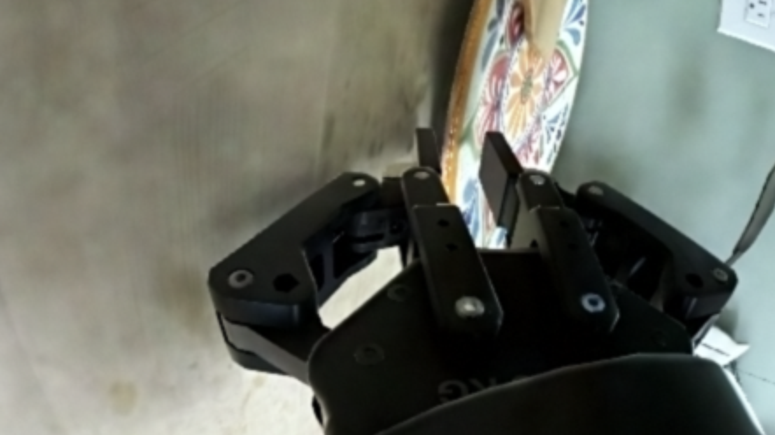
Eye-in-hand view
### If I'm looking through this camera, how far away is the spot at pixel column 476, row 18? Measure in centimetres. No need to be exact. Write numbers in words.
Sixteen centimetres.

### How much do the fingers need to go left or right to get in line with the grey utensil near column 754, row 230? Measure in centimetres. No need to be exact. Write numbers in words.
Right twenty-eight centimetres.

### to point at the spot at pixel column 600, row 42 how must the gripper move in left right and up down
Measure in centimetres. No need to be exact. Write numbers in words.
Right eighteen centimetres, up one centimetre.

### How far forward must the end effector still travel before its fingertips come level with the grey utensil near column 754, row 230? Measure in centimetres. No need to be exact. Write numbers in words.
Five centimetres.

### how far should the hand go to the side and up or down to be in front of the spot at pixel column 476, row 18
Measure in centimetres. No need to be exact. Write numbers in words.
Right one centimetre, up five centimetres.

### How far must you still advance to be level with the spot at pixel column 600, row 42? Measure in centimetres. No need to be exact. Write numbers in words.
Twenty-three centimetres.

